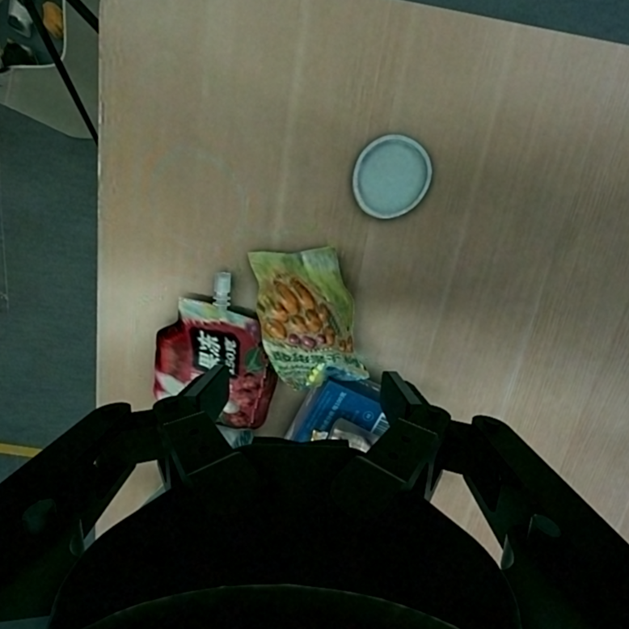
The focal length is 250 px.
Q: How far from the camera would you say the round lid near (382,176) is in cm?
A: 23.9 cm
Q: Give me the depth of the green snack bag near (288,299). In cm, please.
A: 23.2 cm
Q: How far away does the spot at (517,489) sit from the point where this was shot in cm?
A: 6.9 cm
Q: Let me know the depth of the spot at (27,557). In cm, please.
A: 5.2 cm
